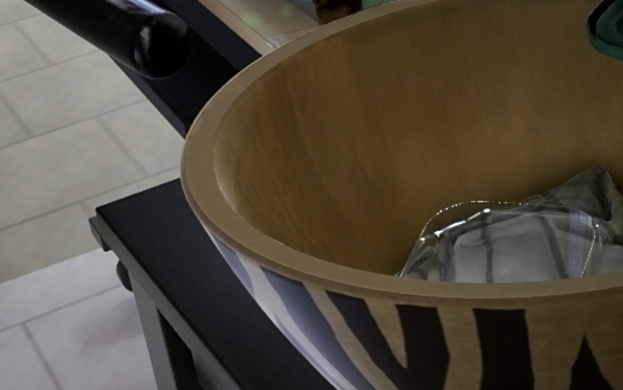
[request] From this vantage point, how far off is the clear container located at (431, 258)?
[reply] 29.0 inches
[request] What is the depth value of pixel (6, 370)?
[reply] 87.0 inches
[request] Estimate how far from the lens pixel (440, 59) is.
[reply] 32.1 inches
